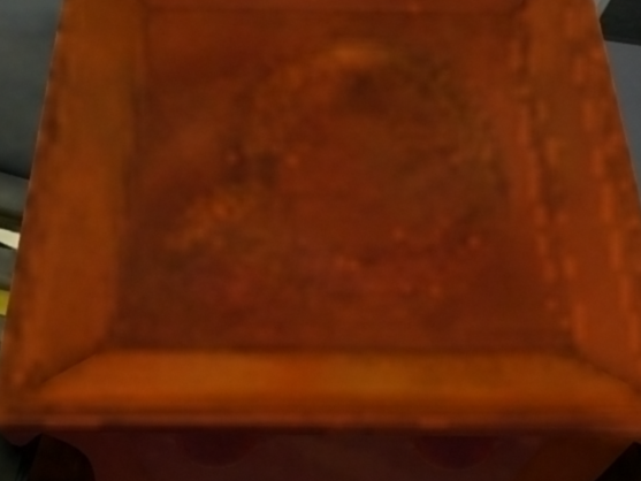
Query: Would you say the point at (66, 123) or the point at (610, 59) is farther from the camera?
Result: the point at (610, 59)
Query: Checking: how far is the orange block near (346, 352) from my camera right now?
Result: 7.1 cm
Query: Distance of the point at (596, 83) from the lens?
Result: 8.1 cm
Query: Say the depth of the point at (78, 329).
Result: 7.0 cm
